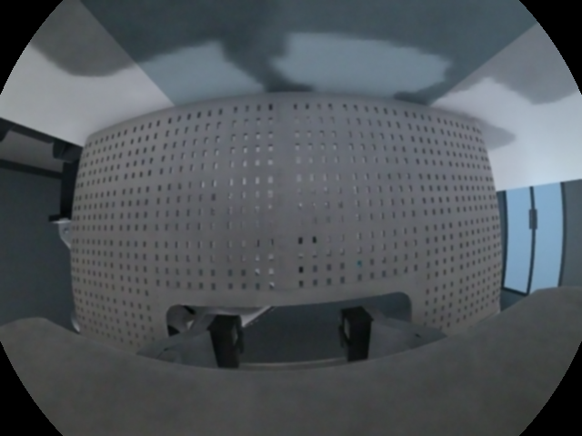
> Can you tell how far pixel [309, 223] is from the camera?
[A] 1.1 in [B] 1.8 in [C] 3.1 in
C
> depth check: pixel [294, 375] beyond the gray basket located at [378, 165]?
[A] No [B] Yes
A
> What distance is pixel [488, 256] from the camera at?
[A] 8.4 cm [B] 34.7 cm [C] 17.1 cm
A
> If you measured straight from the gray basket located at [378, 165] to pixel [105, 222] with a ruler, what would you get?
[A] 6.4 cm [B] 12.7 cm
B
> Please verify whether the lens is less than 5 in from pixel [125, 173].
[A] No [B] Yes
B
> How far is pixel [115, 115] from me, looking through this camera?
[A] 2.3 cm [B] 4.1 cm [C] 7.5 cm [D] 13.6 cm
C
